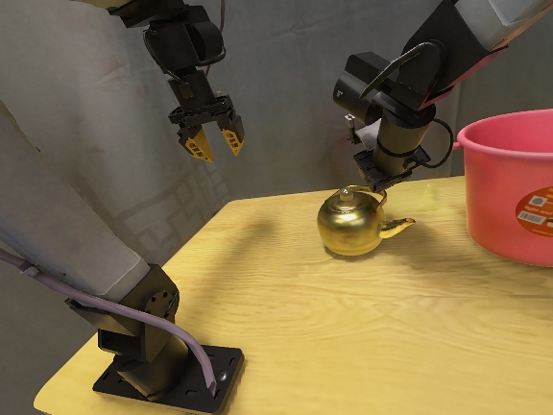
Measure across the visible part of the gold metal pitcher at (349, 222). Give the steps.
Physical span ≈ 14.1 cm
Edge pixels: (322, 240), (386, 200)
Apparent span = √((386 − 322)² + (240 − 200)²) = 75 px
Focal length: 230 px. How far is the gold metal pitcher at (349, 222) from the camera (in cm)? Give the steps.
Depth = focal length × physical span / apparent span = 230 × 14.1 / 75 = 43.2 cm
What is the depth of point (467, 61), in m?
0.194
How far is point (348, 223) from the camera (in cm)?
39.4
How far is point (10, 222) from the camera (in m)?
0.173
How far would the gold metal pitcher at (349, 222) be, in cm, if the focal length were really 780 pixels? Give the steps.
Depth = focal length × physical span / apparent span = 780 × 14.1 / 75 = 146.6 cm
